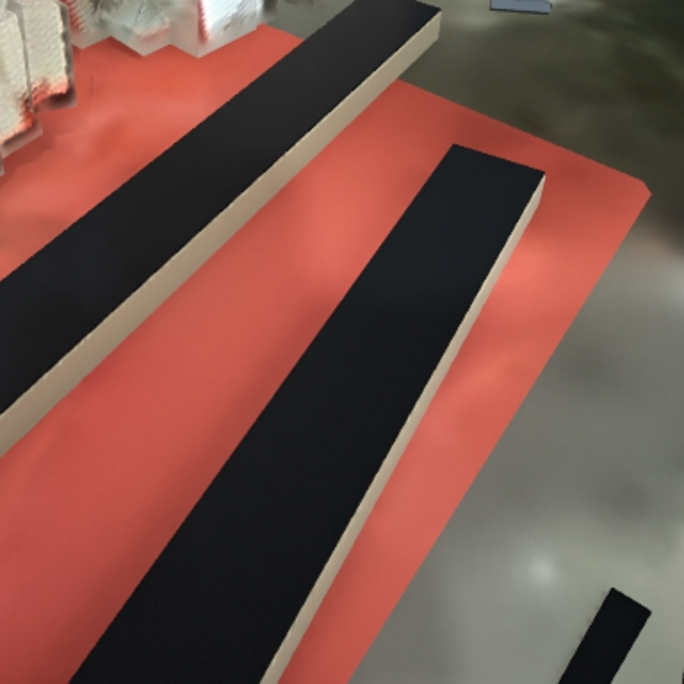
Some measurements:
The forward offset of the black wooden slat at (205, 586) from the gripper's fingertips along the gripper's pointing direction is 0.13 m.
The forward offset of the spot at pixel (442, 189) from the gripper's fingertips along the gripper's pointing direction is 0.28 m.
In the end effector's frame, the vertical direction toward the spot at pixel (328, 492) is down.
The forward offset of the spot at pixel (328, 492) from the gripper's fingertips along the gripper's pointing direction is 0.16 m.
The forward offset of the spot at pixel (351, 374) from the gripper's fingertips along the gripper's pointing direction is 0.20 m.
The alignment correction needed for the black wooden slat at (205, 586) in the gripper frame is 0.04 m left and 0.08 m down.
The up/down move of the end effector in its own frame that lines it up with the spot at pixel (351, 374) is 0.04 m down.
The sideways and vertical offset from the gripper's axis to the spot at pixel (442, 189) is 0.03 m right and 0.00 m up.
